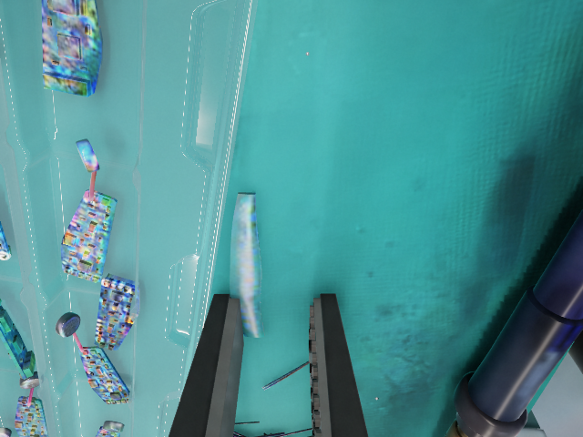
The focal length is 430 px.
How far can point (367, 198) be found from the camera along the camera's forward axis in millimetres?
106

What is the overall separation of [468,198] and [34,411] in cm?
15.9

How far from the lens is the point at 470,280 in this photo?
4.79 inches

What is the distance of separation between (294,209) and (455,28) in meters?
0.053

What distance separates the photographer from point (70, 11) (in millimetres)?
78

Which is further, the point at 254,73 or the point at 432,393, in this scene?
the point at 432,393

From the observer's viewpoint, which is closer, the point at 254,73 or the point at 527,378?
the point at 254,73

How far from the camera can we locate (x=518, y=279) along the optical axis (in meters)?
0.121

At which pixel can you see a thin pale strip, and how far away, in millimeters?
(244, 237), 111 millimeters

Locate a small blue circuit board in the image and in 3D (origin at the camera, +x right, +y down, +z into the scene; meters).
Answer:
[109,307], at (-0.052, 0.025, 0.121)

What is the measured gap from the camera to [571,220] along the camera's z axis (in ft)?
0.361

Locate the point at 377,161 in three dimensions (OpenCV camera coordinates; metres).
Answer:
(0.020, -0.013, 0.101)

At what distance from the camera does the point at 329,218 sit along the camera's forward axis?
0.110 meters

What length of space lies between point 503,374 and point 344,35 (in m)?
0.101

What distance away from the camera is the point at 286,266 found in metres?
0.119

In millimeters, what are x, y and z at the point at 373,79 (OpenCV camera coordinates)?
(17, -29, 90)

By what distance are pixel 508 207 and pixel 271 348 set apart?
0.082 meters

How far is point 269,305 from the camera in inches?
5.01

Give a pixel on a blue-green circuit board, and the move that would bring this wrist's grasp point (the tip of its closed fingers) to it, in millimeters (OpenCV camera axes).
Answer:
(11, 336), offset (-77, 2, -2)
